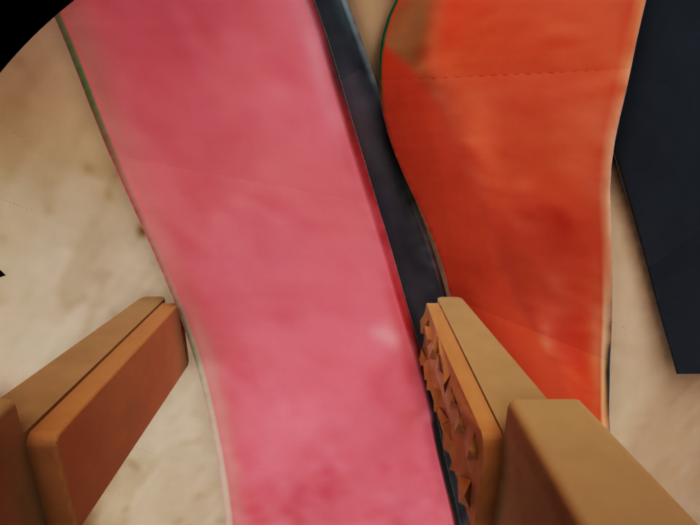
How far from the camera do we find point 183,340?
0.254ft

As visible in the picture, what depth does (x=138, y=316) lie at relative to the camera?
0.070m

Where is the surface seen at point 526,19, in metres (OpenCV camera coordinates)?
(0.029, -0.040, 0.072)

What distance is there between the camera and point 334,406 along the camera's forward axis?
0.081 meters

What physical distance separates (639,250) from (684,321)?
0.022 meters

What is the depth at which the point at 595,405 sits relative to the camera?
0.093 m

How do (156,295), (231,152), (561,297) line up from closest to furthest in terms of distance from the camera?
(231,152), (561,297), (156,295)

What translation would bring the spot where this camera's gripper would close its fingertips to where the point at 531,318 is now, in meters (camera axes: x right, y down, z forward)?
(0.046, -0.001, 0.014)

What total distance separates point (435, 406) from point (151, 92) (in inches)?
2.38

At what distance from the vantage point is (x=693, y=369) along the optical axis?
0.118 metres

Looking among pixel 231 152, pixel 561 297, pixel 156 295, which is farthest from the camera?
pixel 156 295

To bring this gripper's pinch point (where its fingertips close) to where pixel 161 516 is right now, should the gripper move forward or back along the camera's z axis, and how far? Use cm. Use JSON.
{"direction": "forward", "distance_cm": 4.7}

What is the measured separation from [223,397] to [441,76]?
71 millimetres

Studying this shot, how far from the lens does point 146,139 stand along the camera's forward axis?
6.5 centimetres

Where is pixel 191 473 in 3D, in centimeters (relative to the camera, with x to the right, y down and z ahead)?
(-4.4, 5.8, 12.2)

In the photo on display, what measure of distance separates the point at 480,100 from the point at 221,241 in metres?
0.051

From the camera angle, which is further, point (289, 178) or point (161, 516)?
point (161, 516)

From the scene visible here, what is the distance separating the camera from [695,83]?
3.72 inches

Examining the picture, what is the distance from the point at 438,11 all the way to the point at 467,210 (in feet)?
0.123

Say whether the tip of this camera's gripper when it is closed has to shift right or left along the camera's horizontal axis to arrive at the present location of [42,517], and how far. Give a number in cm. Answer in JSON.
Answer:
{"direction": "left", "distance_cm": 2.4}

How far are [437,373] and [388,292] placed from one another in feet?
0.053

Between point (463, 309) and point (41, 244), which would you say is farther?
point (41, 244)

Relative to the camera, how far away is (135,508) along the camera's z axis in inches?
4.89

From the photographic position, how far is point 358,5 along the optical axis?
0.091 meters

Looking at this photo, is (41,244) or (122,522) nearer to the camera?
(41,244)

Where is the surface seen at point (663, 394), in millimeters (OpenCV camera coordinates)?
(90, 38, 128)

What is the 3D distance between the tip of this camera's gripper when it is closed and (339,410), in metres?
0.016
